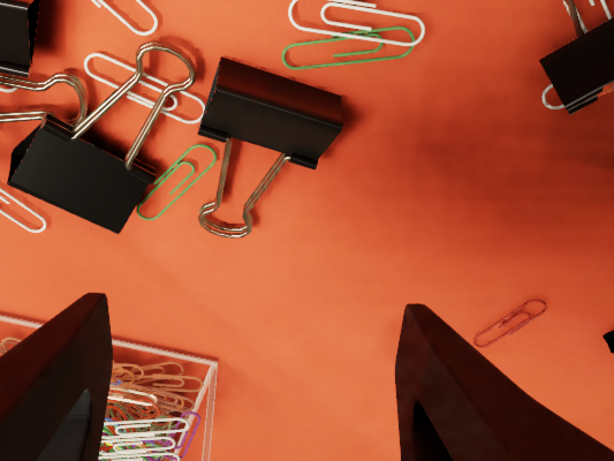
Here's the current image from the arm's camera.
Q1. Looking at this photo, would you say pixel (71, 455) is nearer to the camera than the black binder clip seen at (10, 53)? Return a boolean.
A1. true

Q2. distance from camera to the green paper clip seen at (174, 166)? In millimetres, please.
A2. 200

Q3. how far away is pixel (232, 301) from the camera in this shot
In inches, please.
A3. 9.3

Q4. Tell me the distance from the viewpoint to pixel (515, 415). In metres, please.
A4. 0.078

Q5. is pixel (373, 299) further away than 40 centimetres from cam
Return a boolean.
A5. false

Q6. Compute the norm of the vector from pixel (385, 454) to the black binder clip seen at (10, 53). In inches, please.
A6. 7.9

